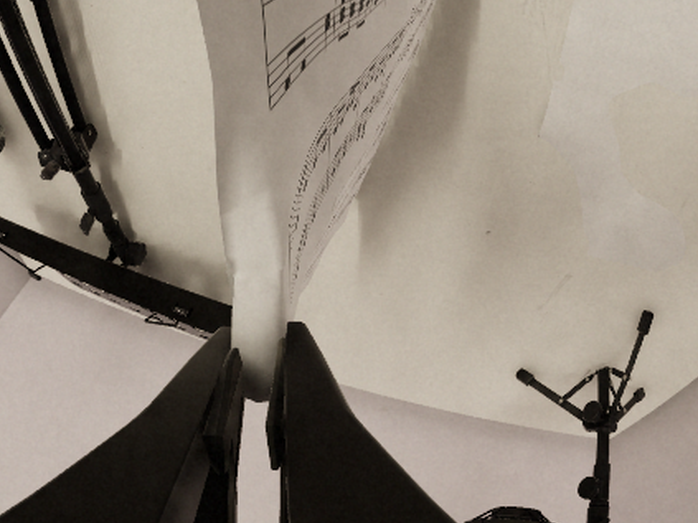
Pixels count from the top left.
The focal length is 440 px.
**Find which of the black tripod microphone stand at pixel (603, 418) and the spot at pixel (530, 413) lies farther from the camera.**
the spot at pixel (530, 413)

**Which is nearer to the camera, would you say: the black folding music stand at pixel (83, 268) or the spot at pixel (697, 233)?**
the spot at pixel (697, 233)

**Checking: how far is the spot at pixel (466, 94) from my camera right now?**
10.4 inches

